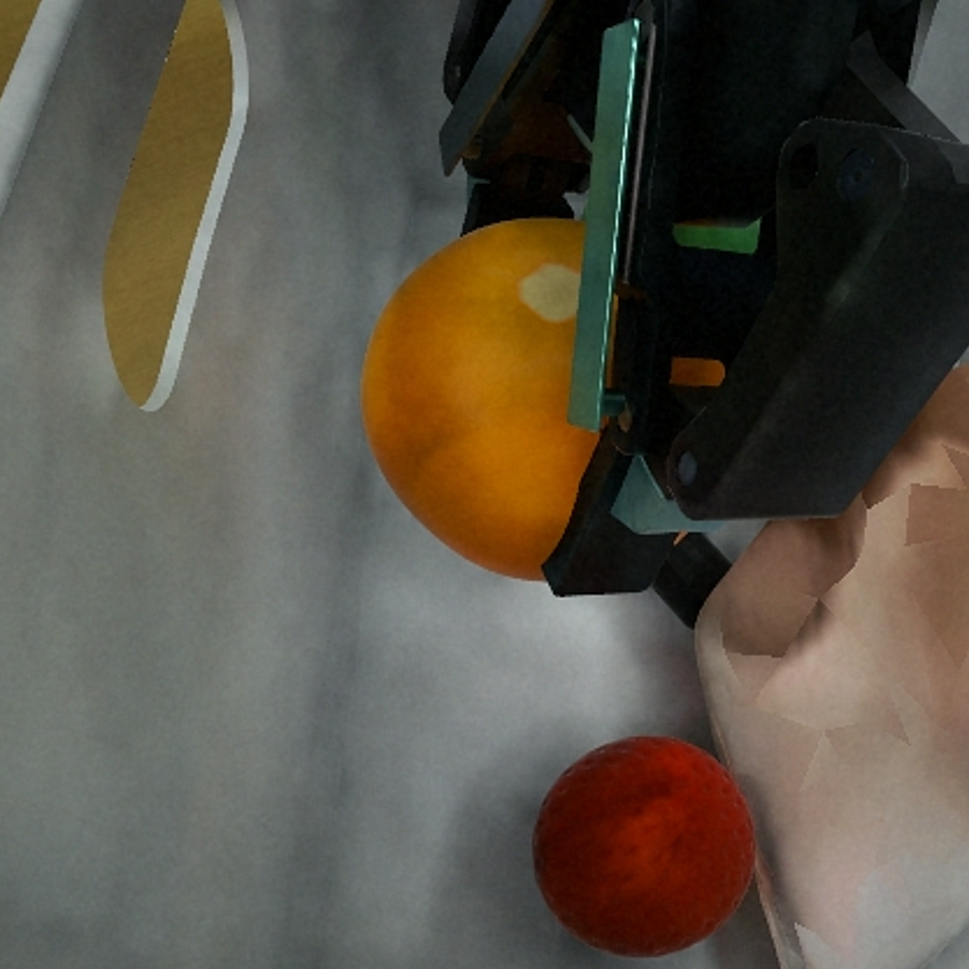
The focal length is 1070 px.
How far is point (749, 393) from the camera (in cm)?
14.2
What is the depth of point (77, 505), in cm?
14.1
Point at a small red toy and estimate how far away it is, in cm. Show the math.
Pixel: (623, 867)
Endpoints: (532, 845), (755, 845)
Span in pixels = 755 - 532 = 223 px
Physical span ≈ 4.4 cm
Distance from the camera = focal length · physical span / span in pixels = 1070 · 4.4 / 223 = 21.1 cm
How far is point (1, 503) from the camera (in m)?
0.122
